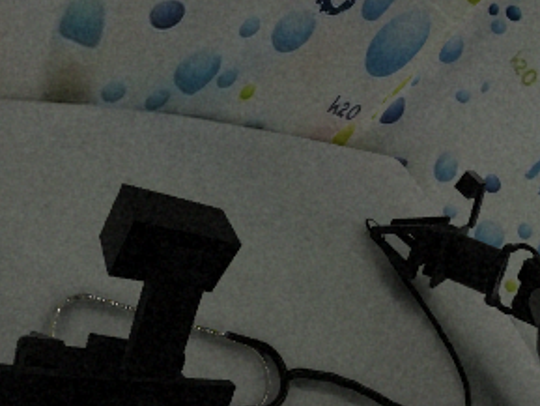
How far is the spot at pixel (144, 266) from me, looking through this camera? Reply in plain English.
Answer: Roughly 16.4 centimetres from the viewpoint.
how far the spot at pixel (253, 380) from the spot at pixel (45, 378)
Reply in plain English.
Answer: I'd say 22.4 centimetres.
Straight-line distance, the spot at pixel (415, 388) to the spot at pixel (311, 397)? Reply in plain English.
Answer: 16.0 centimetres
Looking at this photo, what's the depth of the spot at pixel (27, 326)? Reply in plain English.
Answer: Maybe 27.4 centimetres.
